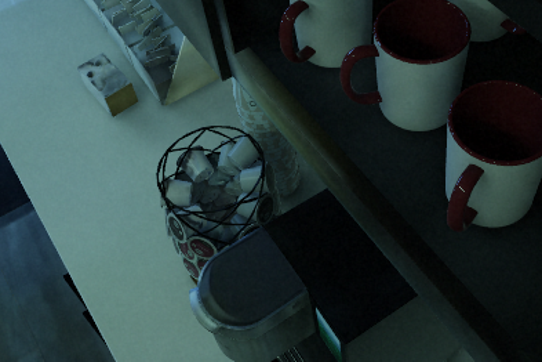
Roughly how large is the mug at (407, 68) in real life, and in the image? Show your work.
True size: about 11.7 cm
Opposite edges: (382, 113), (446, 0)
Size in the image = sqrt((446 - 382)^2 + (113 - 0)^2) = 130 px
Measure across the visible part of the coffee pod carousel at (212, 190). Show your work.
True size: about 19.5 cm
Opposite edges: (167, 229), (263, 148)
Size in the image = sqrt((263 - 167)^2 + (229 - 148)^2) = 126 px
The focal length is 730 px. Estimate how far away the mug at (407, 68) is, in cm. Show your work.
Distance from the camera = focal length * true size / size in the image = 730 * 11.7 / 130 = 65.7 cm
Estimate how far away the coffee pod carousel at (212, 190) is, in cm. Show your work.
Distance from the camera = focal length * true size / size in the image = 730 * 19.5 / 126 = 113.0 cm
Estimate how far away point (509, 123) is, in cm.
60.1
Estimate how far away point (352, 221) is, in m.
0.978
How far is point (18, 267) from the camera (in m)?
2.267
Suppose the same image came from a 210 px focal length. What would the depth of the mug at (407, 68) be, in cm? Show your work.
Distance from the camera = focal length * true size / size in the image = 210 * 11.7 / 130 = 18.9 cm
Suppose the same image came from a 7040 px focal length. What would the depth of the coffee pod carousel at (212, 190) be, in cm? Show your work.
Distance from the camera = focal length * true size / size in the image = 7040 * 19.5 / 126 = 1089.5 cm
